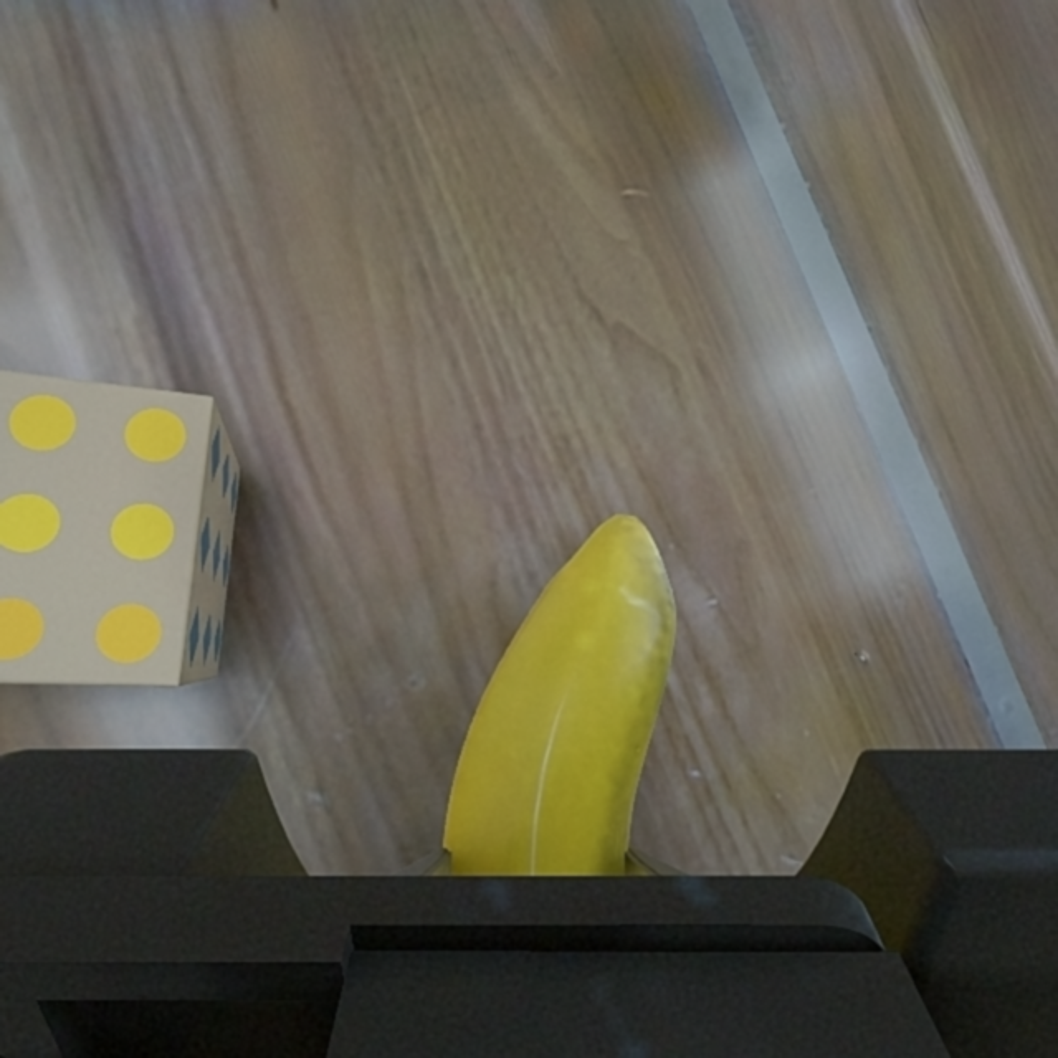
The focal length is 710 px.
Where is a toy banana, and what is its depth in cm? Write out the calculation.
Position in the image: (528, 724)
Endpoints: (489, 684), (655, 720)
Span in the image = sqrt((655 - 489)^2 + (720 - 684)^2) = 170 px
Physical span ≈ 3.7 cm
Depth = focal length * physical span / span in the image = 710 * 3.7 / 170 = 15.5 cm
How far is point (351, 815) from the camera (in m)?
0.185
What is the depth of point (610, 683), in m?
0.148
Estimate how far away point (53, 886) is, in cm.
3.9
